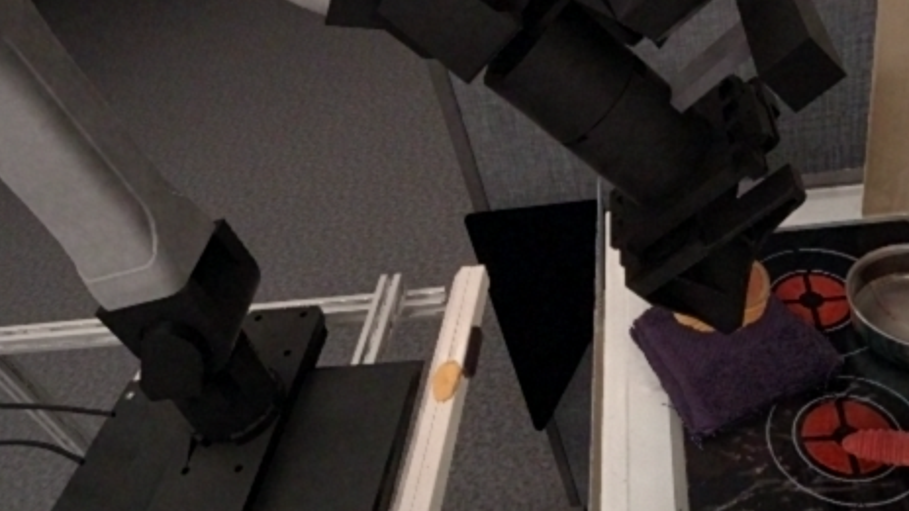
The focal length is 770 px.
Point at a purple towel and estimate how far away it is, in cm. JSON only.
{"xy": [714, 402], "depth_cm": 48.1}
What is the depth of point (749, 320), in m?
0.439
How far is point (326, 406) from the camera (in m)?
0.554
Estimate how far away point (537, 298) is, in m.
0.862
